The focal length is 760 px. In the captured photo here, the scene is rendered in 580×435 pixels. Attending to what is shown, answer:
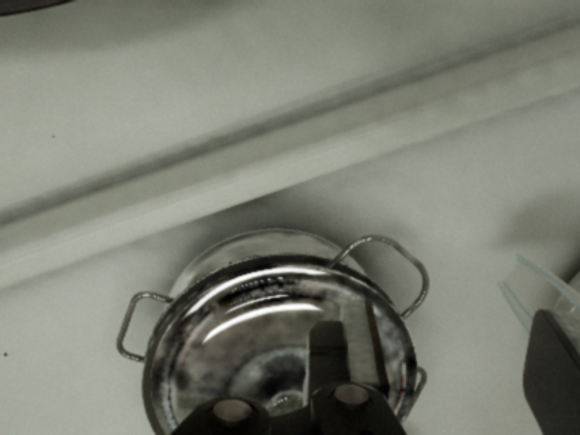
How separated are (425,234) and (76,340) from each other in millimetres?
149

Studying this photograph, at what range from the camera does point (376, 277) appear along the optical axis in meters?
0.314

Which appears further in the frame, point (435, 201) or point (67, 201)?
point (435, 201)

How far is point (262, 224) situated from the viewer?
298mm

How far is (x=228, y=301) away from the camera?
25.3cm

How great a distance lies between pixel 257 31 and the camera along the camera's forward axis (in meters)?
0.265

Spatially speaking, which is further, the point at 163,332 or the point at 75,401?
the point at 75,401

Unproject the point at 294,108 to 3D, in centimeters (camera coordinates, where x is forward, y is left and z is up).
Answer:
(27.7, -0.1, 4.0)

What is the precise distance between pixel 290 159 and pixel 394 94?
4.6cm

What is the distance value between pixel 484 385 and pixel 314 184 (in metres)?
0.129

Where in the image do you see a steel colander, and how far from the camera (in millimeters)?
(395, 246), 264 millimeters

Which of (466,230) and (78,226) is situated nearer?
(78,226)

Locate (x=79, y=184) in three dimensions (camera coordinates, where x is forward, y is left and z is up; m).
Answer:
(0.280, 0.078, 0.012)

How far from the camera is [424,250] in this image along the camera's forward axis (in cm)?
31.1

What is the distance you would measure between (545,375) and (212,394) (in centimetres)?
13.8

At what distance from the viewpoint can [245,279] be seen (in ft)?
0.834

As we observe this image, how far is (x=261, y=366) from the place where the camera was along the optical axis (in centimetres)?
26.0

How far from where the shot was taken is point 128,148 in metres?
0.277
